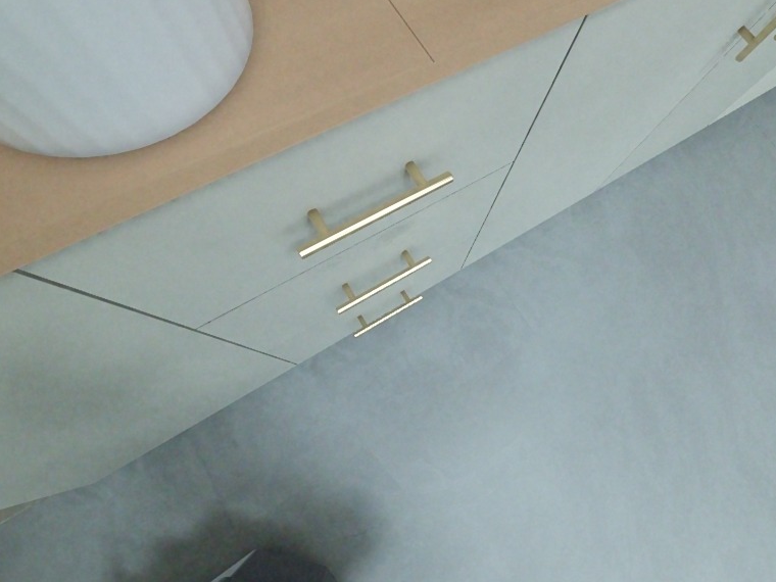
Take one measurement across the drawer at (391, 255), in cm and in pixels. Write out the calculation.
Real size ≈ 40.1 cm
Endpoints: (230, 340), (493, 202)
Size in the image = √((493 - 230)² + (340 - 202)²) = 297 px
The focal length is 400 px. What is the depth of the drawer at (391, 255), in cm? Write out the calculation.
Distance from the camera = focal length × real size / size in the image = 400 × 40.1 / 297 = 54.0 cm
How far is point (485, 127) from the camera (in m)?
0.374
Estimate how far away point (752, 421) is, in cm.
100.1
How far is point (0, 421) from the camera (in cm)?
34.5
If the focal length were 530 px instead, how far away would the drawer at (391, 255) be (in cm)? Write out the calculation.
Distance from the camera = focal length × real size / size in the image = 530 × 40.1 / 297 = 71.6 cm
